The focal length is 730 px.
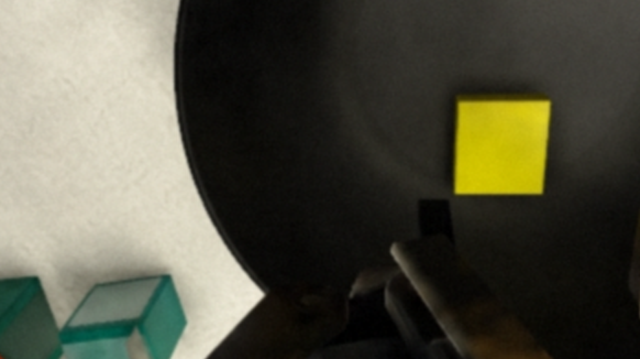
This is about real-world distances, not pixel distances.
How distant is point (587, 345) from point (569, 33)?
96 mm

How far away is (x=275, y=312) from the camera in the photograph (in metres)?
0.116

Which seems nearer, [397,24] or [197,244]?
[397,24]

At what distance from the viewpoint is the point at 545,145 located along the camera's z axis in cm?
23.1

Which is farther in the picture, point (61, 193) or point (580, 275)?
point (61, 193)

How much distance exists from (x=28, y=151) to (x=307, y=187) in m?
0.103

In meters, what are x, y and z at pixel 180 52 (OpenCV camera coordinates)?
(-0.033, -0.030, 0.177)

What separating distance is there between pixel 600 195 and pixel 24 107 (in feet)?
0.649

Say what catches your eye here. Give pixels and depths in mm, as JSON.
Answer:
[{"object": "green block", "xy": [24, 337], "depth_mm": 267}, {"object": "teal-green block", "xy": [118, 347], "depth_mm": 249}, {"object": "yellow block", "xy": [519, 136], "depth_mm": 231}]

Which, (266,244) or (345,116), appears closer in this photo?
(266,244)

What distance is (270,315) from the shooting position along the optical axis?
0.115 metres

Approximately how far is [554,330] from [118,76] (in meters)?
0.164

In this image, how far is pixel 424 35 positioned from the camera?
0.231 metres

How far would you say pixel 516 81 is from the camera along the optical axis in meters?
0.234

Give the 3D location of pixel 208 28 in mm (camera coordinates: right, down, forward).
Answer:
(-28, -38, 188)

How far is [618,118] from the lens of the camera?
234 mm

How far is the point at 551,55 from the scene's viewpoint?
22.9 cm

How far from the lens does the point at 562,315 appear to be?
22.5 centimetres
